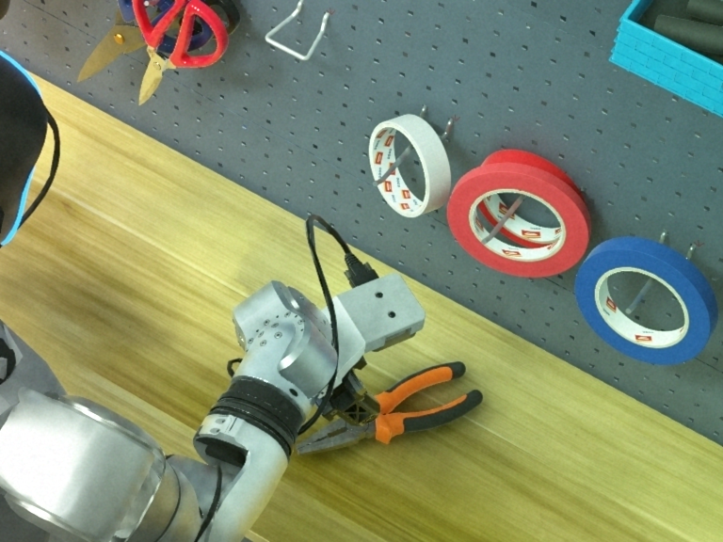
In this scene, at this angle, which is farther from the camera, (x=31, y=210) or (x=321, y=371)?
(x=31, y=210)

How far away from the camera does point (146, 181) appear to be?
1.845m

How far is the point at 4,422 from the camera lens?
1.190m

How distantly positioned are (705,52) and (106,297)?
2.121 ft

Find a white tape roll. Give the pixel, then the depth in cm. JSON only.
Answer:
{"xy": [436, 195], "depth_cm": 160.3}

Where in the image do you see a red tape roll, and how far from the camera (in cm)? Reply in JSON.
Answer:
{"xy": [566, 256], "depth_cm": 160.9}

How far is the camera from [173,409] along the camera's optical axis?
67.44 inches

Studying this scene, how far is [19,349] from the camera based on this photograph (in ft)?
4.018

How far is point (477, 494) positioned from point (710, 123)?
402 mm

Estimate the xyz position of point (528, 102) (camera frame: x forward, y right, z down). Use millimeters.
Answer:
(1550, 128, -129)

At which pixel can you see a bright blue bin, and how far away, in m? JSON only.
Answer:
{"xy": [679, 79], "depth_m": 1.340}

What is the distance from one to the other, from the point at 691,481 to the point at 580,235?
259 millimetres

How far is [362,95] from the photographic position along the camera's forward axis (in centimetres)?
165.8

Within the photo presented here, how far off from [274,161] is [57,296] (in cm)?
22.4

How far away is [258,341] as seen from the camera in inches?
56.86

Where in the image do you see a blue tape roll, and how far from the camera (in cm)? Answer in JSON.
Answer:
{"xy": [691, 345], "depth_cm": 156.0}

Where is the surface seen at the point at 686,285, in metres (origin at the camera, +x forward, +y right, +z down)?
(1.523, 0.244, 0.011)

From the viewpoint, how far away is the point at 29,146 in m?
1.121

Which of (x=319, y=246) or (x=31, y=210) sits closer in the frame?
(x=31, y=210)

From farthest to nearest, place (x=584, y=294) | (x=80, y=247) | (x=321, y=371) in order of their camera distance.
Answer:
1. (x=80, y=247)
2. (x=584, y=294)
3. (x=321, y=371)

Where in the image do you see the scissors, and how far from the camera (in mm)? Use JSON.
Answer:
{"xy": [107, 49], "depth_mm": 1736}

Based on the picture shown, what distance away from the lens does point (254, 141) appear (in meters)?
1.792
